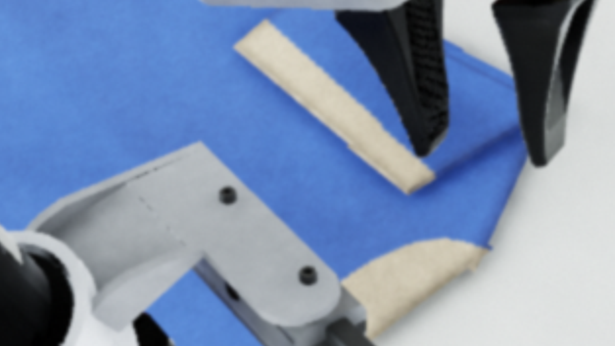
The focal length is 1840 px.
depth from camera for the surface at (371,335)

72.5 centimeters

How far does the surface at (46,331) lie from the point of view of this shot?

53.3 centimeters

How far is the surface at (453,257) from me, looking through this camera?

73.9 centimeters

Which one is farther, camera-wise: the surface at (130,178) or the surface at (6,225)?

The surface at (6,225)

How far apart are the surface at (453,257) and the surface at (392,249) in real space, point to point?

2.5 centimeters

